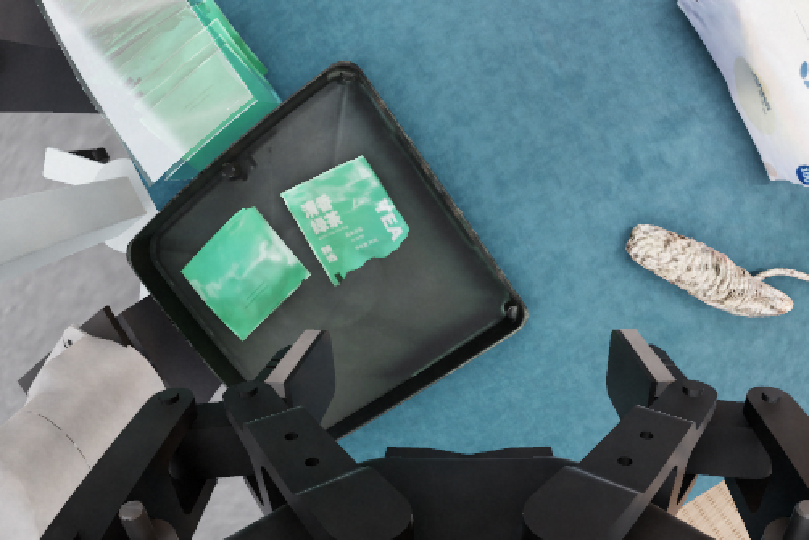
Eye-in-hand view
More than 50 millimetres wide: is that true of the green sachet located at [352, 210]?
Yes
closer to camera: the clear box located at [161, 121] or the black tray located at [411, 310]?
The clear box
